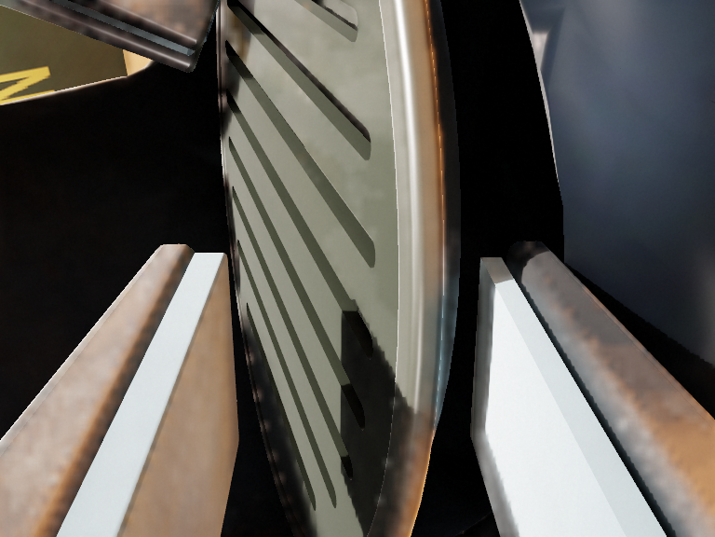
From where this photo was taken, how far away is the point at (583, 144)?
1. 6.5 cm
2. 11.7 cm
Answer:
1. 6.5 cm
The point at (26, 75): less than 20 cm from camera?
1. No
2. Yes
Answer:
1. No
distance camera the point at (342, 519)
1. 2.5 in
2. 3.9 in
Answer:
2. 3.9 in
